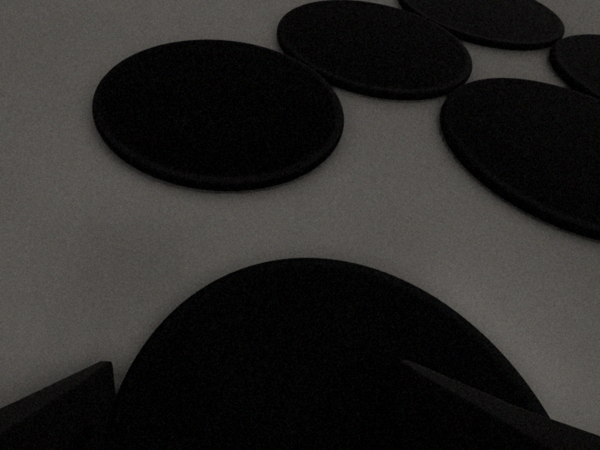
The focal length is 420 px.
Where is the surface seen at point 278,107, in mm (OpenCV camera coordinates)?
(-10, -53, 189)

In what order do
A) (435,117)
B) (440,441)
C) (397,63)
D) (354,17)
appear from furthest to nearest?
(354,17)
(397,63)
(435,117)
(440,441)

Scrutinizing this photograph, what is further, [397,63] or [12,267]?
[397,63]

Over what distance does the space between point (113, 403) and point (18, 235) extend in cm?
6.7

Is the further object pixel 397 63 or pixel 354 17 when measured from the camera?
pixel 354 17

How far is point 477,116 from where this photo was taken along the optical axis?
0.690 feet

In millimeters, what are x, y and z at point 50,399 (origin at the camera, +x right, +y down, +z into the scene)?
(-43, 30, 67)

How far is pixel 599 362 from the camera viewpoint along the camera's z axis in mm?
138

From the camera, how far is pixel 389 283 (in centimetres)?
13.6

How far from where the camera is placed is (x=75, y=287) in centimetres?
11.8

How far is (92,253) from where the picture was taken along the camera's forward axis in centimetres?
12.6

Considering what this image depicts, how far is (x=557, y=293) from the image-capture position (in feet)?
0.50

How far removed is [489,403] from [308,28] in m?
0.23

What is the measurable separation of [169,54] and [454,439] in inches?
7.81

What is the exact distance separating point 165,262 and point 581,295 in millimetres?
138

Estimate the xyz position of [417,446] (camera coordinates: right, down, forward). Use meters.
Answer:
(0.024, 0.047, 0.093)

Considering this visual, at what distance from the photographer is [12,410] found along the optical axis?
0.06 meters

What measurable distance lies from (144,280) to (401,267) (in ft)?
0.28

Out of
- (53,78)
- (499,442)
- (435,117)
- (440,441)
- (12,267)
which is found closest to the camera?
(499,442)

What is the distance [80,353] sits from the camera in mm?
106

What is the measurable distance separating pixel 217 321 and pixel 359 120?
0.12 meters

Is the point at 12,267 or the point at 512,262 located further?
the point at 512,262

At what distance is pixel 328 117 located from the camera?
190 millimetres
